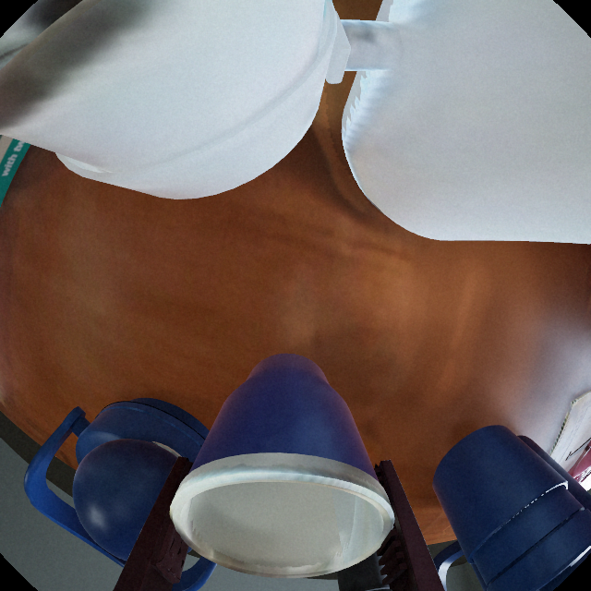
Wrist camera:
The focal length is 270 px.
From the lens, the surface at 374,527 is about 63 mm away.
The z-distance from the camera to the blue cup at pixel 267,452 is 58 mm.
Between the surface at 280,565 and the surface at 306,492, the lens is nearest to the surface at 280,565.
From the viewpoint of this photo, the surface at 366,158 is 109 mm away.
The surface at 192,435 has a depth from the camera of 158 mm.
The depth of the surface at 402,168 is 86 mm.
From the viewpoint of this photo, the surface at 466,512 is 98 mm away.
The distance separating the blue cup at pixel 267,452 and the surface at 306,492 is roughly 73 mm.
